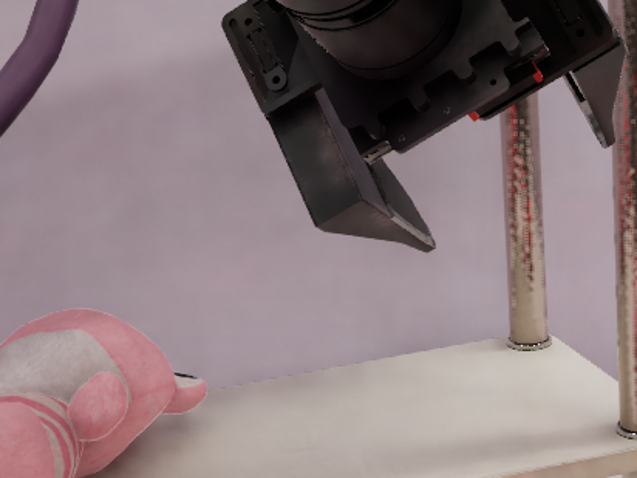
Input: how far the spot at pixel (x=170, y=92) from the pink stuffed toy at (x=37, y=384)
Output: 0.239 metres
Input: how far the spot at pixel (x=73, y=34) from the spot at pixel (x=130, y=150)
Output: 0.080 metres
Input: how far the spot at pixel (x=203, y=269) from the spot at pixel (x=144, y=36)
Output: 0.155 metres
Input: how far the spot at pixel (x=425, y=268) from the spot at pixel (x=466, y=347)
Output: 0.073 metres
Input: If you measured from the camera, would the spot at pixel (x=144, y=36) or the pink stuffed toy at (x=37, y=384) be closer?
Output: The pink stuffed toy at (x=37, y=384)
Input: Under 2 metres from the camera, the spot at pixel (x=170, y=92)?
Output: Yes
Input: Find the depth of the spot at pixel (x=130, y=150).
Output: 1.044 metres
